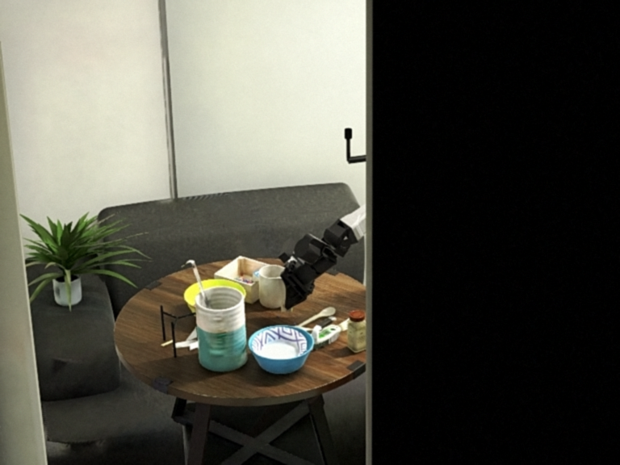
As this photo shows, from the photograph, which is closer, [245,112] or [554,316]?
[554,316]

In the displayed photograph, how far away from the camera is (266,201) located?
5877 mm

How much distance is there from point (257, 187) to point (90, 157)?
2.069ft

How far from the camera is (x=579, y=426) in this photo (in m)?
2.868

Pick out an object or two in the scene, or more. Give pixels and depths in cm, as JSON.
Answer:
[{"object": "pot plant", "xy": [69, 249], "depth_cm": 548.9}, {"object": "blue bowl", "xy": [291, 362], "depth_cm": 426.5}, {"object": "scrub brush", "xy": [333, 331], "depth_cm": 444.7}]

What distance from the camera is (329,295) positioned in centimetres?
467.8

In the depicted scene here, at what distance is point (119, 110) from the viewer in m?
5.715

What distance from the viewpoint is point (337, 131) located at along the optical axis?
5932 millimetres

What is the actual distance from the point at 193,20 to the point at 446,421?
3.080 metres

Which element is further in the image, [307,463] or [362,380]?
[362,380]

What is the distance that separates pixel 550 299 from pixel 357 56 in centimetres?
318.0

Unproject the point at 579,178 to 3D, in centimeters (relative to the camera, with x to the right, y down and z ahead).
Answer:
(43.9, -8.9, 263.2)

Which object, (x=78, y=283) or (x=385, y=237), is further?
(x=78, y=283)

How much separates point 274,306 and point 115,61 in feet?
4.672

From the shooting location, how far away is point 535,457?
2878 millimetres

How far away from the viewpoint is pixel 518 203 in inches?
103.53

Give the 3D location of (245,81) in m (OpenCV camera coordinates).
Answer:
(-0.232, -0.541, 5.761)

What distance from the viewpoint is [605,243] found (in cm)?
270.2
